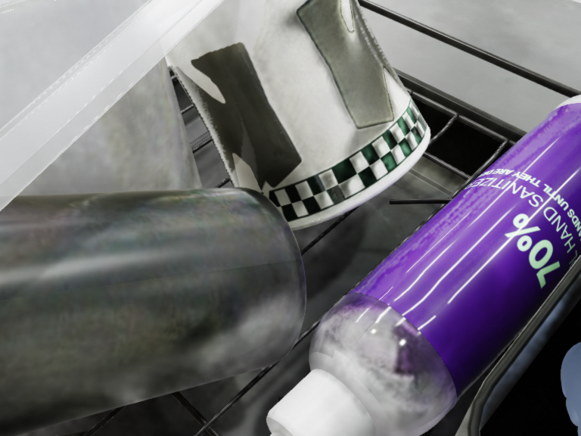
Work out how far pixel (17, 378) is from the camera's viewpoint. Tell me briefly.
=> Pixel (17, 378) appears at a camera distance of 144 mm.
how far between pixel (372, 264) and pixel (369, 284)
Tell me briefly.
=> Pixel (372, 264) and pixel (369, 284) sit about 94 mm from each other.
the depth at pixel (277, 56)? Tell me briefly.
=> The distance between the lens and pixel (277, 56) is 209 mm.
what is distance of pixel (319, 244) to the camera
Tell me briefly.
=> Seen from the camera, pixel (319, 244) lies at a depth of 299 mm.
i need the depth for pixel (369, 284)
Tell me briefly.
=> Measured from the camera, pixel (369, 284) is 196 mm away.
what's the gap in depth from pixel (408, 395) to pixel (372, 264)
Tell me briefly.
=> The camera's distance to pixel (372, 264) is greater than its distance to pixel (408, 395) by 115 mm.
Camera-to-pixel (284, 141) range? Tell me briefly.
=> The depth of pixel (284, 141) is 220 mm.
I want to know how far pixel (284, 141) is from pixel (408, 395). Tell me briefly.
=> Taking depth into account, pixel (284, 141) and pixel (408, 395) are 96 mm apart.
